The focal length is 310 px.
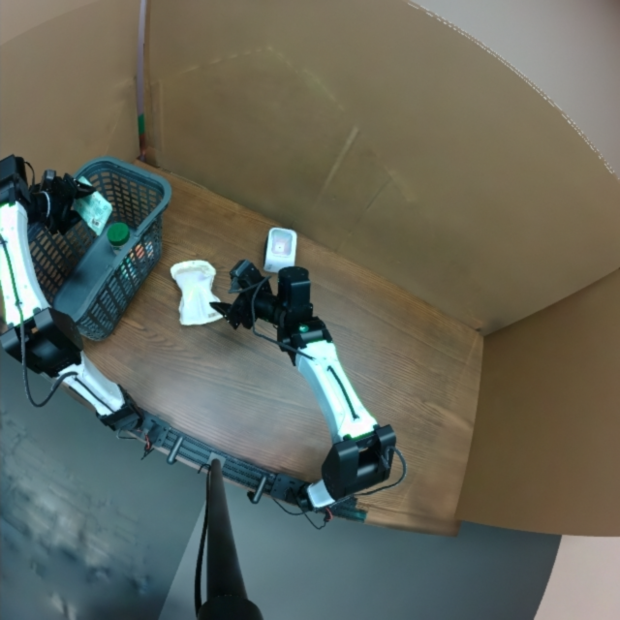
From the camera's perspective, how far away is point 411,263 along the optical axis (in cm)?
97.2

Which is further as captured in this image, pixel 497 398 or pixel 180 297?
pixel 497 398

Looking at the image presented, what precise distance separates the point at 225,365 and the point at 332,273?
0.468 meters

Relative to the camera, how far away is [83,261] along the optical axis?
0.749 meters

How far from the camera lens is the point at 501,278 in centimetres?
85.4

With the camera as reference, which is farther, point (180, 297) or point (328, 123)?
point (180, 297)

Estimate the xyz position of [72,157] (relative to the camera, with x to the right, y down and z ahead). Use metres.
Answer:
(-0.722, -0.463, 0.655)

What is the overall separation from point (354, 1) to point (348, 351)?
914mm

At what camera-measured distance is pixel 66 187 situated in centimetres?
41.5

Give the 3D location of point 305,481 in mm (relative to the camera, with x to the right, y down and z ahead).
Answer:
(-11, 453, 724)

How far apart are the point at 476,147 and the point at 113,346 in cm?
104.2

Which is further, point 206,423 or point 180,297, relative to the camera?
point 180,297

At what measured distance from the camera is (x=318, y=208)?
921mm

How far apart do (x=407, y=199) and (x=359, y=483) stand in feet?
2.265

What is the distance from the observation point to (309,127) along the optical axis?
67.9 centimetres

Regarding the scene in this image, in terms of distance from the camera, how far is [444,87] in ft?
1.544

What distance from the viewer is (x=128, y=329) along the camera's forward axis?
0.758m

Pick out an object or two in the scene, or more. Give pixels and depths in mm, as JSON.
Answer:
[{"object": "gray plastic basket", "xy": [91, 277], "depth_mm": 745}, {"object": "black cable", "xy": [197, 581], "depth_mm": 138}, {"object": "light green wet wipes pack", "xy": [89, 212], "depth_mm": 515}]
